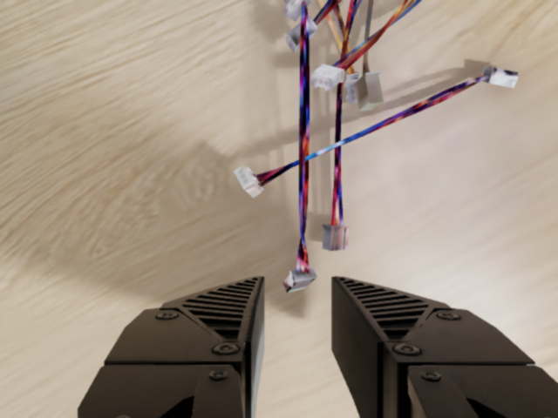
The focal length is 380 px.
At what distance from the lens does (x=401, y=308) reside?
0.100 meters

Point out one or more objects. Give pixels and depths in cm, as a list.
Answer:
- wire connector (367,84): 13.8 cm

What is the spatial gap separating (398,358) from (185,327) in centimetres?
4.5

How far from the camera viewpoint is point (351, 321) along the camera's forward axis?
10.4 centimetres

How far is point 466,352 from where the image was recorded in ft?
0.232

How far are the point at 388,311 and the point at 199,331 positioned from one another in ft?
0.155

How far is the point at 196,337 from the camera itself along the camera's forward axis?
79mm

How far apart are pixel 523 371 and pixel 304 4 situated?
0.400ft

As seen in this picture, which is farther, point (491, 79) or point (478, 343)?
point (491, 79)

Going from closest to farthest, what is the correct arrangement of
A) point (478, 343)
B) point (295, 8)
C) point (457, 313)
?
point (478, 343) → point (457, 313) → point (295, 8)

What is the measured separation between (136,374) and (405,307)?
6.9 cm

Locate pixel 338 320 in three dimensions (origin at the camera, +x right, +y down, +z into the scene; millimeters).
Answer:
(20, 37, 125)

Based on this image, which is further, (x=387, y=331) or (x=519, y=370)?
(x=387, y=331)

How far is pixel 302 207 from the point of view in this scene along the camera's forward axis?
139 millimetres

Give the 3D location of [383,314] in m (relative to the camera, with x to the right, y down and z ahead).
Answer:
(0.026, 0.026, 0.094)

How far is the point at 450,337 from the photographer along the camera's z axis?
0.258ft

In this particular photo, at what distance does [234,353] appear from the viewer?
0.229 feet

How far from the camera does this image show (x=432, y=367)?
0.064 metres
